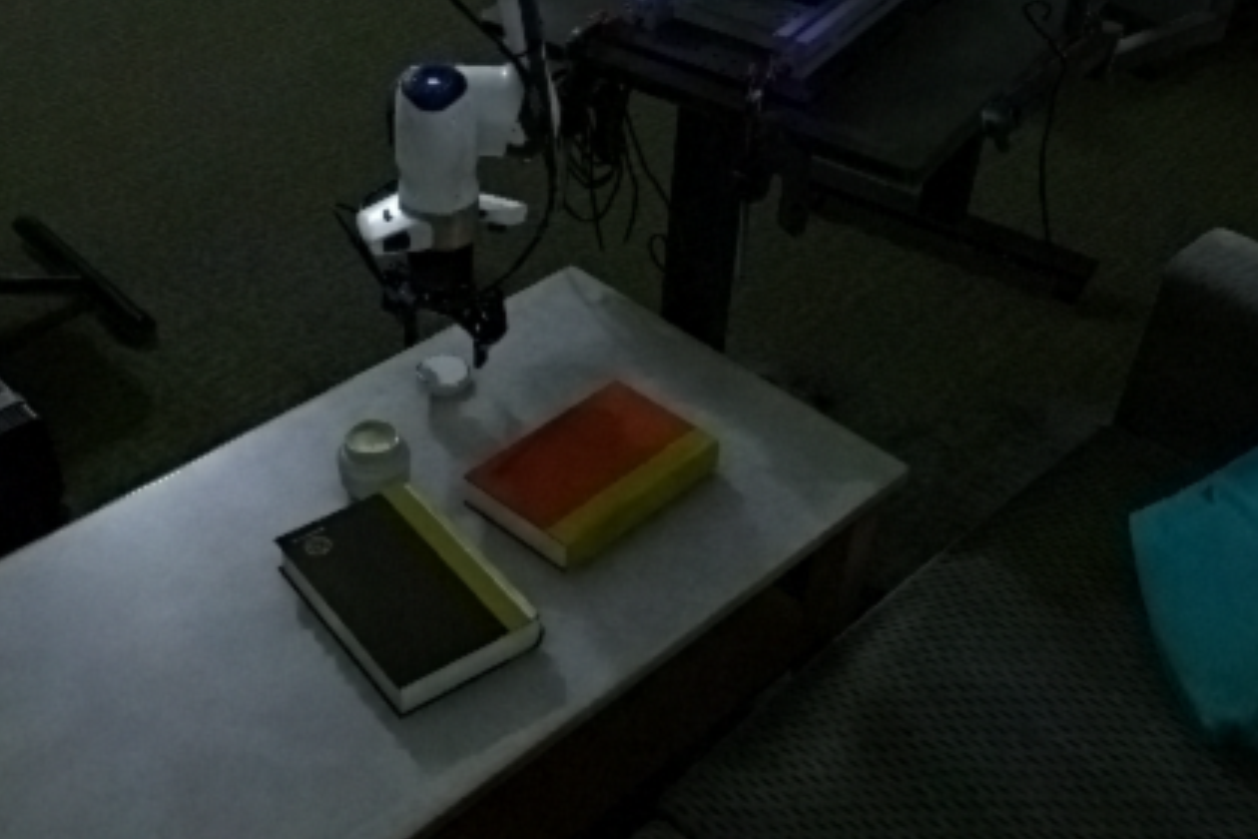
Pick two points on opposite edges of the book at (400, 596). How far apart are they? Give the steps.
Actual size ~ 16.7 cm
Edges: (341, 645), (470, 540)
Size in the image = sqrt((470 - 341)**2 + (645 - 540)**2) = 166 px
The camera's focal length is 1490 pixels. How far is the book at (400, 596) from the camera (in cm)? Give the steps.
Distance = focal length * actual size / size in the image = 1490 * 16.7 / 166 = 149.9 cm
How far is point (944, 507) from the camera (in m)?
2.312
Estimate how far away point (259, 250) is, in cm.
277.0
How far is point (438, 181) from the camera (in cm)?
156.1
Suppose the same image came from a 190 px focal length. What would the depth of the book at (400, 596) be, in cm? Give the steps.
Distance = focal length * actual size / size in the image = 190 * 16.7 / 166 = 19.1 cm
